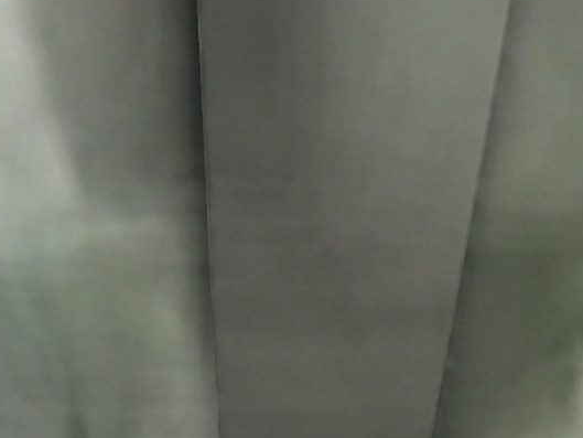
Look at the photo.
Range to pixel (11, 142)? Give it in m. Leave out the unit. 0.095
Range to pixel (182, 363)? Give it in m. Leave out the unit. 0.109
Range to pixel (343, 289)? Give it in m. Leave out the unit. 0.099
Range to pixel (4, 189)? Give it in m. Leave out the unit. 0.098
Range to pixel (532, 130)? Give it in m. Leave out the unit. 0.098
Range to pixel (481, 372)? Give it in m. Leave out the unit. 0.112
